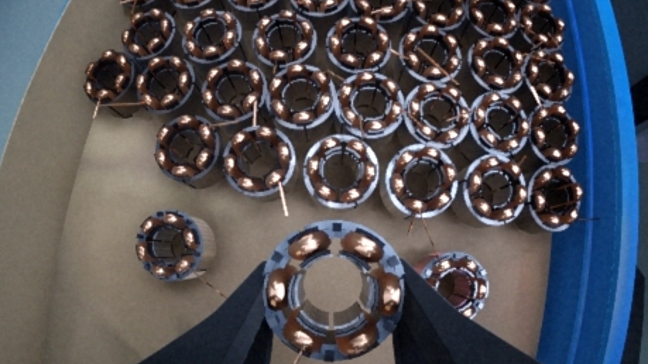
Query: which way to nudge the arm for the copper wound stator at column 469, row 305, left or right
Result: I'd say right.
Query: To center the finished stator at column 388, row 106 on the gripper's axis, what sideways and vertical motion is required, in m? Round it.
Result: It's 0.03 m right and 0.02 m up in the gripper's frame.
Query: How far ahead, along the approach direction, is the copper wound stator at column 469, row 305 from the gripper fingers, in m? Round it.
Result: Close to 0.03 m.
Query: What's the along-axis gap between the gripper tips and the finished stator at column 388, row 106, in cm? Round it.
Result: Roughly 10 cm.
